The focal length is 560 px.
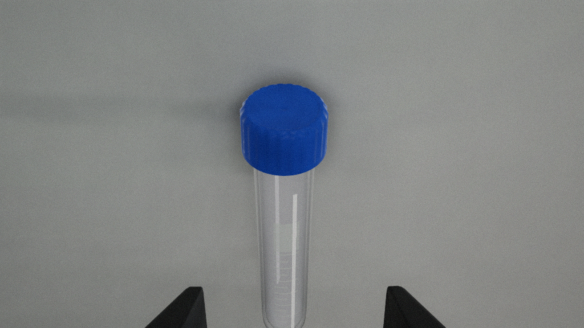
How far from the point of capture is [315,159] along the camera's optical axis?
13.5cm

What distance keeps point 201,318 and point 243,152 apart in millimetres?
43

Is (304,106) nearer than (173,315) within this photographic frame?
No

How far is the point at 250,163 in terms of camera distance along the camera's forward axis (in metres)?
0.136

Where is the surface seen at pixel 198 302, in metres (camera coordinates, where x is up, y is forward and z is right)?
(-0.026, 0.107, -0.018)

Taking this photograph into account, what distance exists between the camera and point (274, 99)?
0.446 feet

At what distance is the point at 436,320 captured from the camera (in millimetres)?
94

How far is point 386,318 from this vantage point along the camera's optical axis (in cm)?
11.3

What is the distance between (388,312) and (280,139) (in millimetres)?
44

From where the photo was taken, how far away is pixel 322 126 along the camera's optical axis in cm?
13.0

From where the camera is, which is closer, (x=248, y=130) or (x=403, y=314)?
(x=403, y=314)

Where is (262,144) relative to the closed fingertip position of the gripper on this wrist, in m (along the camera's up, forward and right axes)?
(0.034, 0.013, -0.007)

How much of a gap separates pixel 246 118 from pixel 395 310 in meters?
0.055

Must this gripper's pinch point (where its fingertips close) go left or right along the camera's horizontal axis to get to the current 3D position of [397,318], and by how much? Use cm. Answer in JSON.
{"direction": "right", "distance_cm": 1.8}

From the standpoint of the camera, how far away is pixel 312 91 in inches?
5.42

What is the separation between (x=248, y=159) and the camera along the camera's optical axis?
5.35 inches

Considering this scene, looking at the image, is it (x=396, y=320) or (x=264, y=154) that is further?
(x=264, y=154)

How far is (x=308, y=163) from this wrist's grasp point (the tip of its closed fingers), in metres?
0.035

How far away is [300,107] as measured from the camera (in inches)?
5.26

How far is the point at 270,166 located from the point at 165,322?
4.9 centimetres

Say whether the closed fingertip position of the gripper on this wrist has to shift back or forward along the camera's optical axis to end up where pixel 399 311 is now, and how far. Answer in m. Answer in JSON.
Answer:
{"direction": "back", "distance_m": 0.017}

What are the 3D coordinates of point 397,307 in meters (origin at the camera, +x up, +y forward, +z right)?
(-0.026, 0.101, 0.019)

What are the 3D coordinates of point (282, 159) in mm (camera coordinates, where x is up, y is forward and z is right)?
(1, 130, -2)
